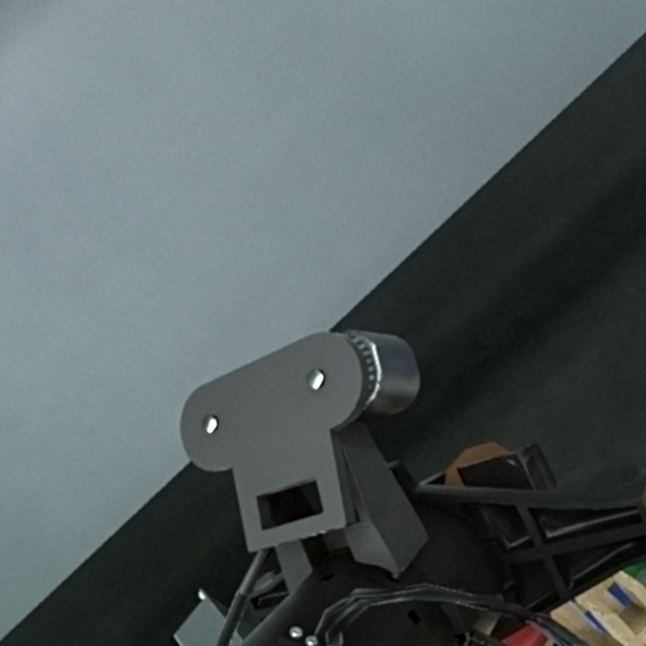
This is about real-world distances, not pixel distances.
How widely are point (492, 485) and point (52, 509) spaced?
0.801 m

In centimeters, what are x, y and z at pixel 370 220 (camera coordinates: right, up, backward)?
(5.2, 11.2, -98.7)

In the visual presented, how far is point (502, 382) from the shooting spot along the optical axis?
0.757m

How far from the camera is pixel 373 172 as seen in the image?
969 millimetres

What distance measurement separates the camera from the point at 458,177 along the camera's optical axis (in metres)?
1.002

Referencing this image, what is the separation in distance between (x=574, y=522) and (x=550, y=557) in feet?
0.045

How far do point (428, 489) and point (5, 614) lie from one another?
2.943ft

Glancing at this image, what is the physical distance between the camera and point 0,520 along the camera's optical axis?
97.5 centimetres

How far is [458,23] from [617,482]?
54.0 cm

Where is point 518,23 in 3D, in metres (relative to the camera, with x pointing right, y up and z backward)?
(0.204, 0.313, -0.961)

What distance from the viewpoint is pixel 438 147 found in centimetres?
98.2

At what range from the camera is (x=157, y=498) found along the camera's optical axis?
3.321 ft

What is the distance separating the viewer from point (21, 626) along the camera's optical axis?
3.337 feet

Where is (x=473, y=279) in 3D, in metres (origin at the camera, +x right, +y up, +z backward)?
(0.151, 0.042, -0.896)

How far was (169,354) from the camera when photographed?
969 millimetres

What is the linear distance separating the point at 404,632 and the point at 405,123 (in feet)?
2.582

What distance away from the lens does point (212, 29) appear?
0.867 meters
